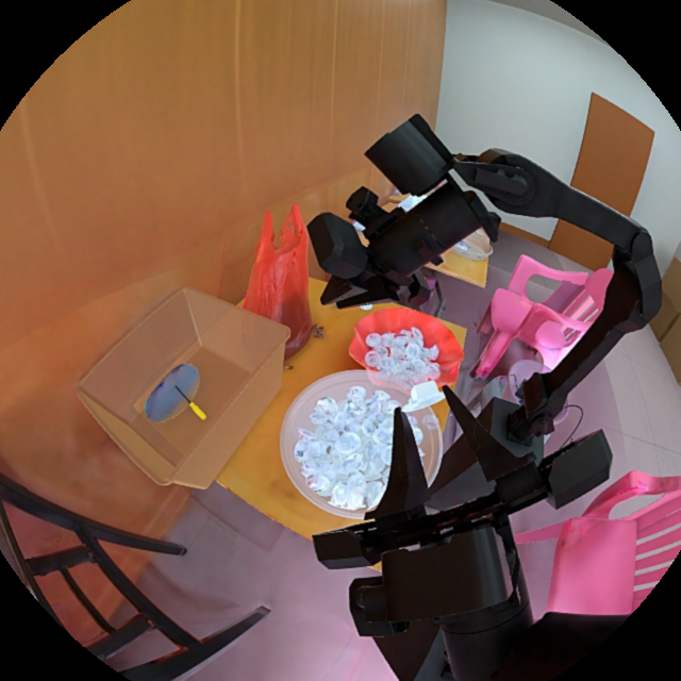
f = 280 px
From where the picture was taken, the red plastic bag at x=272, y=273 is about 50.9 cm away.
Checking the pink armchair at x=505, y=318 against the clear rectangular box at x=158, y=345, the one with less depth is the clear rectangular box.
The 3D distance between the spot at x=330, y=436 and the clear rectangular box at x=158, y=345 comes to 39.7 cm.
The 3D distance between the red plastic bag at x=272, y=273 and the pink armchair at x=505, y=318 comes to 98.0 cm.
